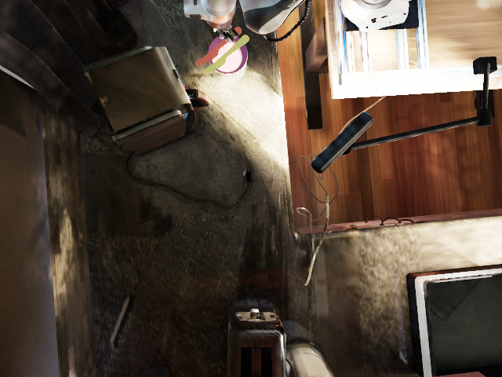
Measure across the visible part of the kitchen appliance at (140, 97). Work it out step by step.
True size ≈ 20.3 cm
Edge pixels: (104, 114), (181, 80)
Size in the image = √((181 - 104)² + (114 - 80)²) = 84 px
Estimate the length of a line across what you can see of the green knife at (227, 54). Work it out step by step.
True size ≈ 16.9 cm
Edge pixels: (206, 73), (248, 37)
Size in the image = √((248 - 206)² + (73 - 37)²) = 55 px
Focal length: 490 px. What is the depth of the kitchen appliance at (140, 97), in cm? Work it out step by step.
Depth = focal length × true size / size in the image = 490 × 20.3 / 84 = 118.4 cm
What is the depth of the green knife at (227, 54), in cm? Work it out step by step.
Depth = focal length × true size / size in the image = 490 × 16.9 / 55 = 150.6 cm
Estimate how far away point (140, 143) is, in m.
1.32
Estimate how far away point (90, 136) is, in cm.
145.6
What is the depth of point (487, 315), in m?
1.56
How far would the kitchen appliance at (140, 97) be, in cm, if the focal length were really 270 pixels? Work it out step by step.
Depth = focal length × true size / size in the image = 270 × 20.3 / 84 = 65.2 cm
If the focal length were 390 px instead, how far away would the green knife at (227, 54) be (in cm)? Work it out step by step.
Depth = focal length × true size / size in the image = 390 × 16.9 / 55 = 119.8 cm
